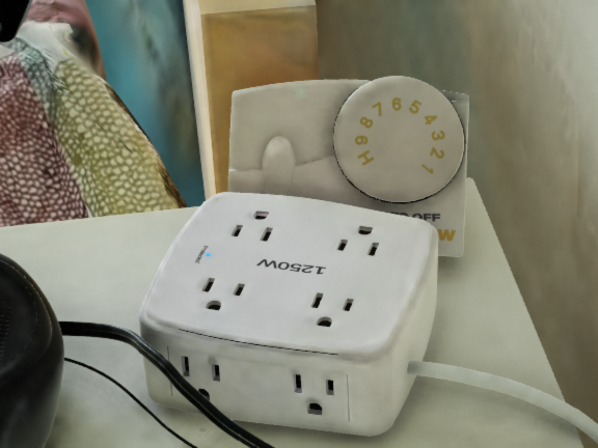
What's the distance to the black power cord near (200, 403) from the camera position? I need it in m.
0.63
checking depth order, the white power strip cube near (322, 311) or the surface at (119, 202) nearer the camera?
white power strip cube near (322, 311)
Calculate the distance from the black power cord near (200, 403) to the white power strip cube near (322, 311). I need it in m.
0.07
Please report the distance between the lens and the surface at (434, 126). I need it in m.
0.74
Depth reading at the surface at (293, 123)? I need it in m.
0.75
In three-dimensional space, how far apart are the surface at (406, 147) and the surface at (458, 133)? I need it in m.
0.02
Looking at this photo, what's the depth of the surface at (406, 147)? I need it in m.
0.74
